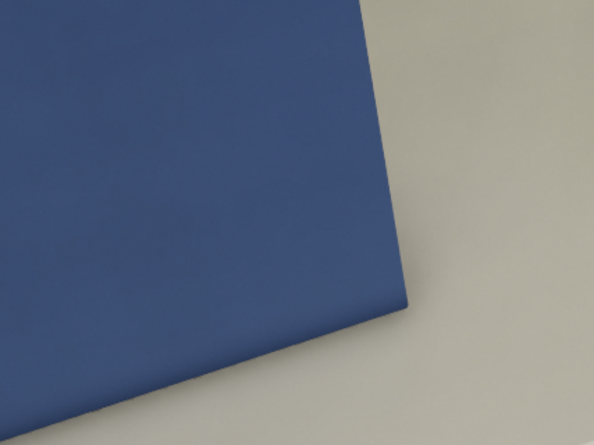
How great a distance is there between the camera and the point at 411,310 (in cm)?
25.9

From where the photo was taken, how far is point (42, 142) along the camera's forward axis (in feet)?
0.673

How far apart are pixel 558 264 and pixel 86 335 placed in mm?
118

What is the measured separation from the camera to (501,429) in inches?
8.95

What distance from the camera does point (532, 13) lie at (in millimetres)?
357

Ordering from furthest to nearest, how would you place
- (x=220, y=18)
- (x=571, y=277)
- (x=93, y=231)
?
1. (x=571, y=277)
2. (x=93, y=231)
3. (x=220, y=18)

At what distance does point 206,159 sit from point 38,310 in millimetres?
52

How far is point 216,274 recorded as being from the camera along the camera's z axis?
0.237m

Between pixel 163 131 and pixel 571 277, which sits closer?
pixel 163 131

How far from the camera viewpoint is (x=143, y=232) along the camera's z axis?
225mm

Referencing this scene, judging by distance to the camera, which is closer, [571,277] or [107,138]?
[107,138]

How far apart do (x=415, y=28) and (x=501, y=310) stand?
14.3 cm

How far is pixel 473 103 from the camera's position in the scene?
1.057 feet

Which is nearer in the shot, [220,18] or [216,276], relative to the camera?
[220,18]

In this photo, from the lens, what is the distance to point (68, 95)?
0.200m

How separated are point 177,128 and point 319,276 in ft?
0.182

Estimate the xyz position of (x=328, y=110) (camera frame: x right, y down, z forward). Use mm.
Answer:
(7, -24, 218)

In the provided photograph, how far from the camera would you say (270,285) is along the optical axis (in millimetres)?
243

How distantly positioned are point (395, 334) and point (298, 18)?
3.49 inches

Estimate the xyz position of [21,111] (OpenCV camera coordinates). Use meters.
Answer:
(-0.053, -0.021, 0.200)

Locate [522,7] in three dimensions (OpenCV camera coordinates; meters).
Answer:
(0.080, -0.077, 0.361)

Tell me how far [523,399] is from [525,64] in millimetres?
139

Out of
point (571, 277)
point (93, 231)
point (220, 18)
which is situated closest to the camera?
point (220, 18)
